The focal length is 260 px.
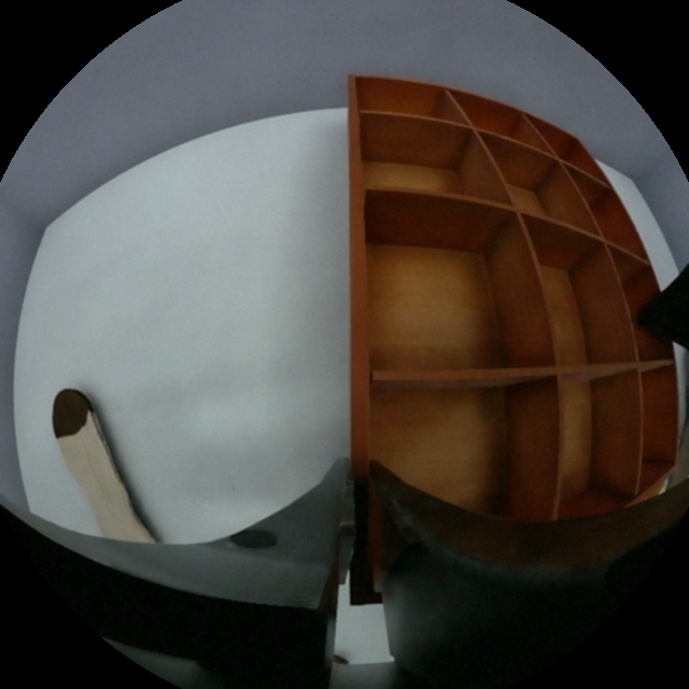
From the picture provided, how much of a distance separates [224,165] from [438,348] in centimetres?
24.0

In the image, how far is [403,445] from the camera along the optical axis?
0.392ft

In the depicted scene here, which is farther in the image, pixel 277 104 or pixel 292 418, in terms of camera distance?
pixel 277 104

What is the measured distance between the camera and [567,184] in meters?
0.122

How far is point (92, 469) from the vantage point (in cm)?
12.2

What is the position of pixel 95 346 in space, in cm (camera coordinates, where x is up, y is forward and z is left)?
(-0.1, 15.2, 21.2)

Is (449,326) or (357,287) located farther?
(449,326)

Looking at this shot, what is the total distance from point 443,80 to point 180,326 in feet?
1.198

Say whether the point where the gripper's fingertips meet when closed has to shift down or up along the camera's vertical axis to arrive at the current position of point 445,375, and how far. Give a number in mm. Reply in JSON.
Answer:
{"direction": "up", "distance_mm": 33}

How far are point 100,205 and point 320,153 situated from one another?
277 mm

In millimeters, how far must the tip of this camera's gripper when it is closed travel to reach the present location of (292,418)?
57

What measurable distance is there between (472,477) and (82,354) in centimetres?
30.8

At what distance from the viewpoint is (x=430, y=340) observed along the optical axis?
132mm

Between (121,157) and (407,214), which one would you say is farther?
(121,157)

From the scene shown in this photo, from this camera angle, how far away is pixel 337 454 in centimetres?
13.9

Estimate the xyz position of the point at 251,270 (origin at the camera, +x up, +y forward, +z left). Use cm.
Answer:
(4.9, 16.2, 6.2)

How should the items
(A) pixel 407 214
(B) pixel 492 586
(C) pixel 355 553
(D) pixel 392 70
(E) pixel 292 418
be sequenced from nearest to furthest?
(B) pixel 492 586 → (C) pixel 355 553 → (A) pixel 407 214 → (E) pixel 292 418 → (D) pixel 392 70

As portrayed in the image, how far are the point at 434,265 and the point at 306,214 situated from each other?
0.318 feet

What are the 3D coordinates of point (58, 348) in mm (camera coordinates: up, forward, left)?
(-4, 151, 289)

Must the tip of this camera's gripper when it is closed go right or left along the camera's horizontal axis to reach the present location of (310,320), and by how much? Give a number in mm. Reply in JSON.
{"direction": "left", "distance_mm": 25}

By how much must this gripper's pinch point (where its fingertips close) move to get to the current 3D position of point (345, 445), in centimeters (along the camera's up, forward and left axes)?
(-1.3, 4.2, 0.5)

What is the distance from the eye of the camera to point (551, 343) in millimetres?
87

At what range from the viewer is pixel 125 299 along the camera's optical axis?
160mm

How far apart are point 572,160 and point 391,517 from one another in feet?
1.191

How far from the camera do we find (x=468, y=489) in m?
0.113

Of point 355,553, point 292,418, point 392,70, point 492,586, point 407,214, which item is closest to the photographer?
point 492,586

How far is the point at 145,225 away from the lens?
0.175 meters
